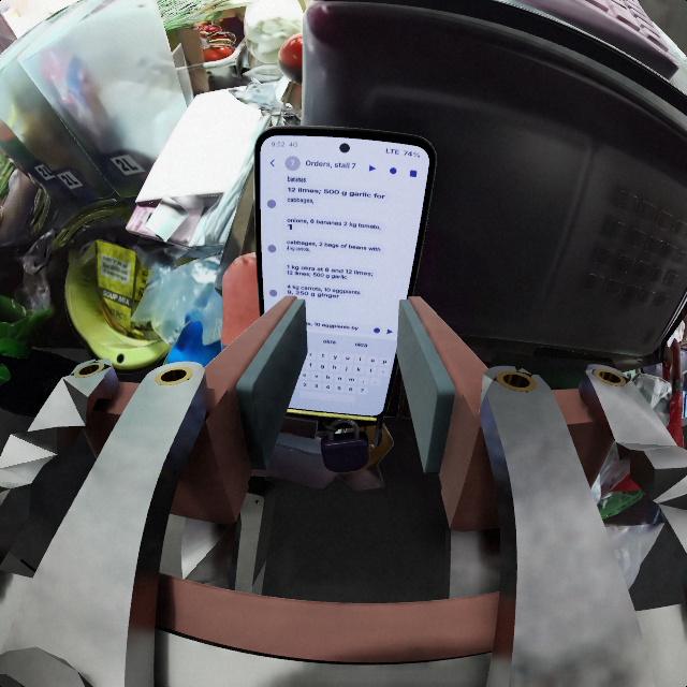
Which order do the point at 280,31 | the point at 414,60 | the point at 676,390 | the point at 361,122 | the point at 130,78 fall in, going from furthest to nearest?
1. the point at 280,31
2. the point at 130,78
3. the point at 676,390
4. the point at 361,122
5. the point at 414,60

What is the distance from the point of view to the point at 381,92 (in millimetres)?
107

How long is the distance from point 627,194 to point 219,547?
0.697 ft

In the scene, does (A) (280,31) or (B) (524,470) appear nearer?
(B) (524,470)

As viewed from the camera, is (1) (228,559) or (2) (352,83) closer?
(1) (228,559)

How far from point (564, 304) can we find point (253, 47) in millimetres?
438

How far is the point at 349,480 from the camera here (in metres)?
0.43

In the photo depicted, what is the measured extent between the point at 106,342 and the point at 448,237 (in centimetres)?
41.8

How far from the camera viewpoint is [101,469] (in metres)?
0.03

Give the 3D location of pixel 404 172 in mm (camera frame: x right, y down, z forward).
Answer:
(24, -68, 120)

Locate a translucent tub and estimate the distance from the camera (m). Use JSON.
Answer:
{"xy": [61, 149], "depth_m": 0.235}

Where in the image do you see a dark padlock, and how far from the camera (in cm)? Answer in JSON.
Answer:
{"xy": [340, 450], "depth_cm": 21.4}

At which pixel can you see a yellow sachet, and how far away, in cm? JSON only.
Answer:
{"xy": [112, 272], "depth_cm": 36.8}

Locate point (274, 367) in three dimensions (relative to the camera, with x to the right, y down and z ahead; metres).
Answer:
(-0.014, 0.005, 0.069)

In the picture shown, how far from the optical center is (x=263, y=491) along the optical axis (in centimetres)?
84.4

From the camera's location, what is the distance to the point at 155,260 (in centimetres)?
32.0

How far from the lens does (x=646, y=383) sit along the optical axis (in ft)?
0.55

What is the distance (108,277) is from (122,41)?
0.986ft

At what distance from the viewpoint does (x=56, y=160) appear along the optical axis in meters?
0.25

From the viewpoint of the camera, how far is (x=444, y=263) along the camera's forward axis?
0.521 ft
